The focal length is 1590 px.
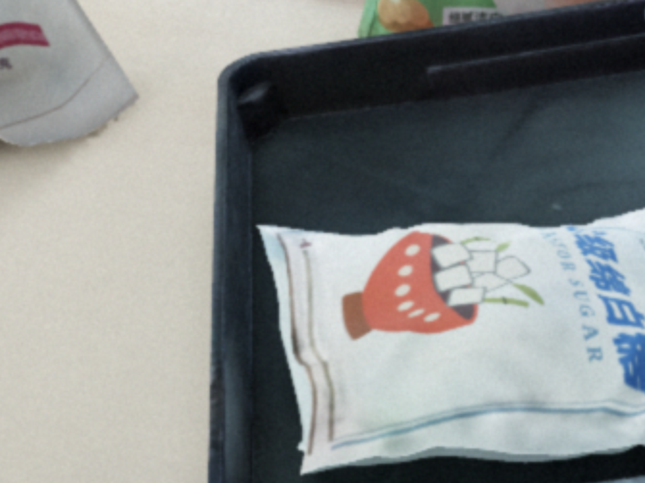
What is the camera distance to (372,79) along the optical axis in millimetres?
679

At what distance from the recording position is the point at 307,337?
51.1 centimetres

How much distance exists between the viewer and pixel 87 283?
2.056ft

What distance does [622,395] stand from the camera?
474 millimetres

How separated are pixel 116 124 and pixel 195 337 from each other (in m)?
0.16

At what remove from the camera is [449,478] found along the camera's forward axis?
1.661ft

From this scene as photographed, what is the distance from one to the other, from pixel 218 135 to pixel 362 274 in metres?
0.13

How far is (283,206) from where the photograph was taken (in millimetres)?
638

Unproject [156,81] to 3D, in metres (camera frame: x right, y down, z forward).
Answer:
(-0.078, -0.075, 0.744)

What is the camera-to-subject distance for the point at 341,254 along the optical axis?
1.736ft

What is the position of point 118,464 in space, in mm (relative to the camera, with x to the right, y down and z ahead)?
(-69, 75, 543)

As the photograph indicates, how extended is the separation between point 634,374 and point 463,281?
6.1cm

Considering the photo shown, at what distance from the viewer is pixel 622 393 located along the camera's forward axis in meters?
0.47

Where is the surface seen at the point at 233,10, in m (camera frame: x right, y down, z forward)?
(-0.044, -0.115, 0.789)

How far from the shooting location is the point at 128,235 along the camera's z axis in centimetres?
64.9

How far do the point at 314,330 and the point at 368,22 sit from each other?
26.0 centimetres

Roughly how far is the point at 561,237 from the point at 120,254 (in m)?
0.20
